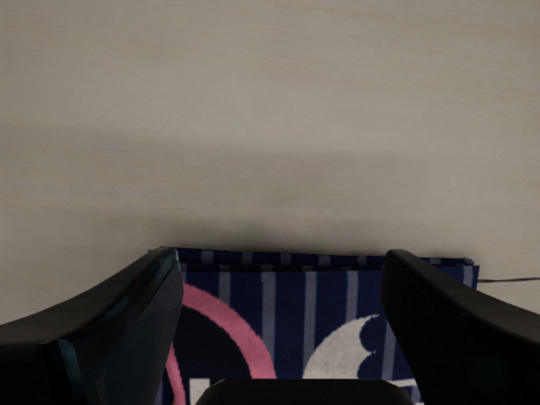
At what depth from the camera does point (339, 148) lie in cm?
21.6

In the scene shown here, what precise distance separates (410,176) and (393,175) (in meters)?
0.012

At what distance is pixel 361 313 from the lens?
20.9 cm

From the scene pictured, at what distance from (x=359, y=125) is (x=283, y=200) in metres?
0.069

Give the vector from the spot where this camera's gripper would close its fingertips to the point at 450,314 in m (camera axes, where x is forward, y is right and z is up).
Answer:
(-0.044, 0.041, -0.001)

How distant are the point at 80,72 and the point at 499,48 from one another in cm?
26.2

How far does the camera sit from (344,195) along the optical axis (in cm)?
22.2

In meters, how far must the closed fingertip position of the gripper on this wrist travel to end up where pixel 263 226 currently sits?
0.097

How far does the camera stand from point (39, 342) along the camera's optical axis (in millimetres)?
56

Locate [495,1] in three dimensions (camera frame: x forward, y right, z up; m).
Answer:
(0.207, 0.141, 0.126)

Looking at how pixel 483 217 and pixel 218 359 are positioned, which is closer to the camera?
pixel 218 359

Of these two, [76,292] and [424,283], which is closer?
[424,283]

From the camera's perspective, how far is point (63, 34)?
19.4cm

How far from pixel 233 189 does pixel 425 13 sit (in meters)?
0.163

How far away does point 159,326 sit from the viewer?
0.096m

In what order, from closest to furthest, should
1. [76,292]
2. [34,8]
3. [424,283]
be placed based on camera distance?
[424,283] → [34,8] → [76,292]

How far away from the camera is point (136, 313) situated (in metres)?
0.081

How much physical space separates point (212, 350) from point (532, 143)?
0.828 feet

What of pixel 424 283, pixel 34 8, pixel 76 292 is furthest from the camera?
pixel 76 292

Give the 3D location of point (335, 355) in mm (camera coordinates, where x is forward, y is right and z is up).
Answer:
(212, 42, -98)

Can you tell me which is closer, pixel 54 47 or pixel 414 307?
pixel 414 307

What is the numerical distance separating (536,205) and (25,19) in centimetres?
34.8

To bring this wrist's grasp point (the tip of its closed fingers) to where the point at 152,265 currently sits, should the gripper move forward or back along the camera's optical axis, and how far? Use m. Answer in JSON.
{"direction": "back", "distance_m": 0.020}

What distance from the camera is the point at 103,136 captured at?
20.5cm

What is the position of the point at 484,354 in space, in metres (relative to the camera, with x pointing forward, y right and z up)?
(0.068, 0.044, -0.031)

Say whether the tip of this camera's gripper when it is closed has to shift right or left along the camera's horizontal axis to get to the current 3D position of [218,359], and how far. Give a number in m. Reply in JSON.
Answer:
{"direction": "left", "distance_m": 0.035}

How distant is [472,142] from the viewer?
221 mm
